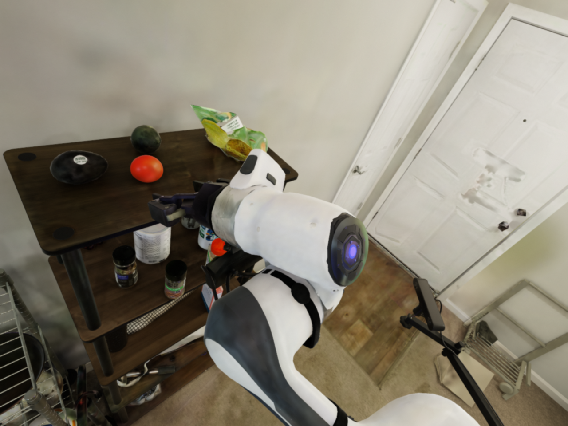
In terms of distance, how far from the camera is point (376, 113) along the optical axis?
177.3 cm

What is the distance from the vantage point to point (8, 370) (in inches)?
34.65

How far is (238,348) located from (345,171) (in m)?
1.911

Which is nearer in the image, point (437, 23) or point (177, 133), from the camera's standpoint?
point (177, 133)

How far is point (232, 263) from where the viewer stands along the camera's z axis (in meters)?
0.388

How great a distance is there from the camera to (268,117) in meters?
1.163

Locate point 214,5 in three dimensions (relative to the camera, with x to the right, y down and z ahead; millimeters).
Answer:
(-189, -562, 748)

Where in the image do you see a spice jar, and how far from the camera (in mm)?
(126,279), 746 mm

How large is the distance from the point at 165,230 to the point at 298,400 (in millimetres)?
647

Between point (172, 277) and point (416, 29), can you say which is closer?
point (172, 277)

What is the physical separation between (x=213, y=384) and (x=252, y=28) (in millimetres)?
1762

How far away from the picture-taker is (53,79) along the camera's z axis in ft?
2.060

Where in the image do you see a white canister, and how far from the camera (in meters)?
[154,247], 0.805 meters

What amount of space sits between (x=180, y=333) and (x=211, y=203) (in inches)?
35.78

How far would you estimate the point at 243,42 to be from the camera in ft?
2.868

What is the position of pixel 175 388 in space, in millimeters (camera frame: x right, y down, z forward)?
(-592, 964, 1518)

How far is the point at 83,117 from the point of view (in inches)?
28.15

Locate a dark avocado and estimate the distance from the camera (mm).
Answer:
(74, 164), 508 mm

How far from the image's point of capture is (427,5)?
1.388m

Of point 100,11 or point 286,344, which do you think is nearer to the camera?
point 286,344
